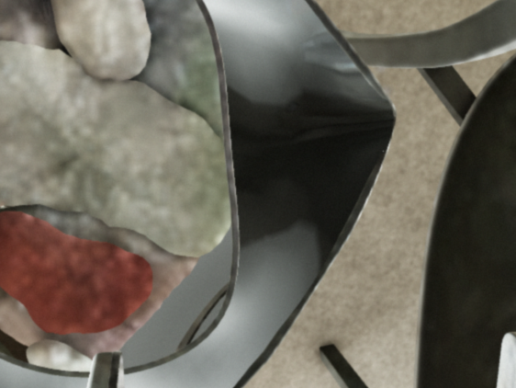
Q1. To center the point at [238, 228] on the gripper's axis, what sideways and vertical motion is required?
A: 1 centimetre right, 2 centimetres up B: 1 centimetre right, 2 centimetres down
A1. B

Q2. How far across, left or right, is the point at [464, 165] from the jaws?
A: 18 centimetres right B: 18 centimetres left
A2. A

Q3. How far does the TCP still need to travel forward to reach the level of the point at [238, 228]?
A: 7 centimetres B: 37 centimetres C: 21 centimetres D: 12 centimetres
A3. C

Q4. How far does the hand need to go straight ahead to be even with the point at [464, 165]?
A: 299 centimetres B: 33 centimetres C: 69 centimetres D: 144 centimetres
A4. B

